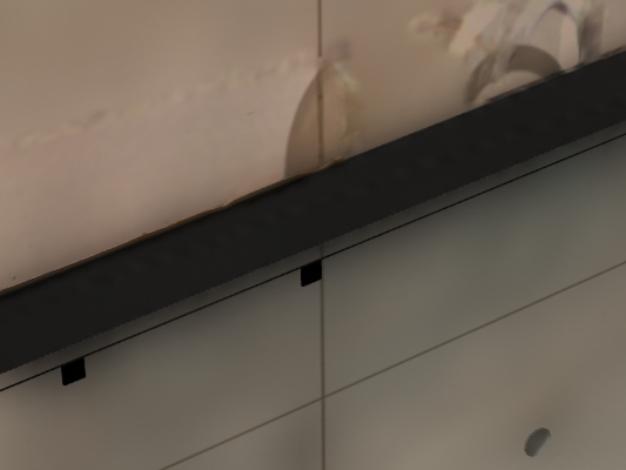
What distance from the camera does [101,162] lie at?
6.370 feet

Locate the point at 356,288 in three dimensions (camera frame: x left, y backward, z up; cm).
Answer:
(-4.6, -222.7, -5.6)

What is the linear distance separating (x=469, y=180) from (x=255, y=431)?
35.0 cm

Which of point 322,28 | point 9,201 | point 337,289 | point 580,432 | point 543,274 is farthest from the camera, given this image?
point 580,432

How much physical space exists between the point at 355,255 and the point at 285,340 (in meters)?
0.11

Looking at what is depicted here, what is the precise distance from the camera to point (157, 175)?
1.99 metres

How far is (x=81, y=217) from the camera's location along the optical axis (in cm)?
195.9

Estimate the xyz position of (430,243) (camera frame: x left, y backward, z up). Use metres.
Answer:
(-0.126, -2.262, -0.009)

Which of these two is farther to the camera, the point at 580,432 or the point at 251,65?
the point at 580,432

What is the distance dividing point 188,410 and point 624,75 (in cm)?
60.5

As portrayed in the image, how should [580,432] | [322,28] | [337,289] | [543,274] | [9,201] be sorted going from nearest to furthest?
[9,201] < [322,28] < [337,289] < [543,274] < [580,432]

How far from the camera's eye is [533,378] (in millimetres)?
2484

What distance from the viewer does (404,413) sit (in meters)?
2.37

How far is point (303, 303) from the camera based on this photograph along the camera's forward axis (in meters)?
2.19

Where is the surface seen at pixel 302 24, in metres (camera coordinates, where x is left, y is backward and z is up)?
(0.010, -2.005, 0.200)

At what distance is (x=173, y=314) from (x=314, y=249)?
0.17m

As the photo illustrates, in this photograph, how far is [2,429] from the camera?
2.03m

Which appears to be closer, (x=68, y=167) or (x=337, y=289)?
(x=68, y=167)

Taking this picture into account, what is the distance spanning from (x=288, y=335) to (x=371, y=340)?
121 millimetres

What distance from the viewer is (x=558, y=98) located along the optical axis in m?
2.27

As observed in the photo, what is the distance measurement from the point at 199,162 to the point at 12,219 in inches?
7.85

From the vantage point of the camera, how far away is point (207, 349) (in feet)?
7.02

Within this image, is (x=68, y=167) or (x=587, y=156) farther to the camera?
(x=587, y=156)
